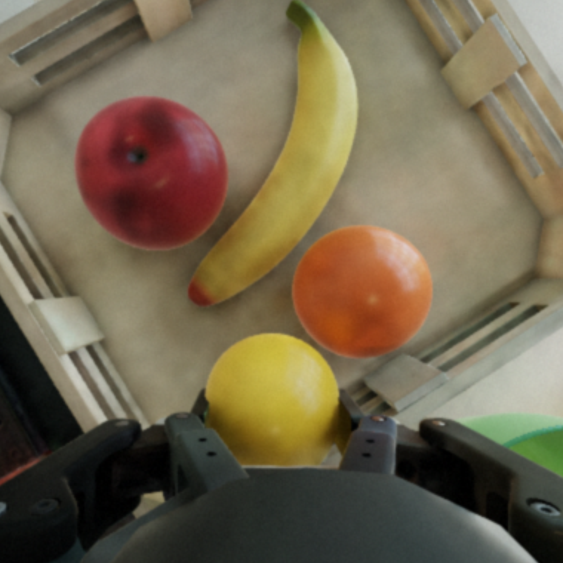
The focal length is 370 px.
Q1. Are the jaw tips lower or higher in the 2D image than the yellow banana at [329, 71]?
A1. lower

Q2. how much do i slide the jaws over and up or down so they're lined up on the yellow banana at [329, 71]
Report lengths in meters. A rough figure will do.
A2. right by 0.03 metres and up by 0.18 metres

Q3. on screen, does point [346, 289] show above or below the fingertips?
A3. above

